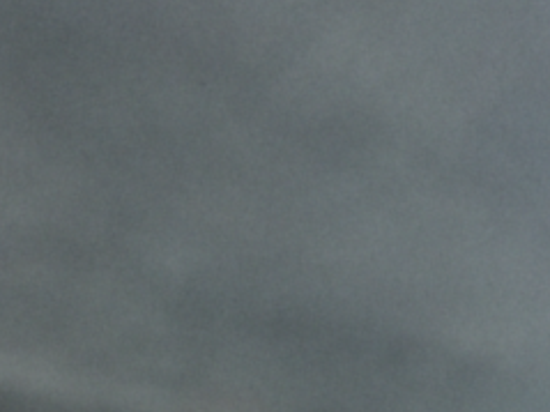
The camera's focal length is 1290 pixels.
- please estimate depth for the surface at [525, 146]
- 13.6 centimeters
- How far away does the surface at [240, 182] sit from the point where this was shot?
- 13.7 centimeters
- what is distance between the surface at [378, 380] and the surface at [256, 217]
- 3.3 centimeters
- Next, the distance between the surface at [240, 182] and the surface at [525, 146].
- 3.0 centimeters
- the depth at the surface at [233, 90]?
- 12.9 centimeters
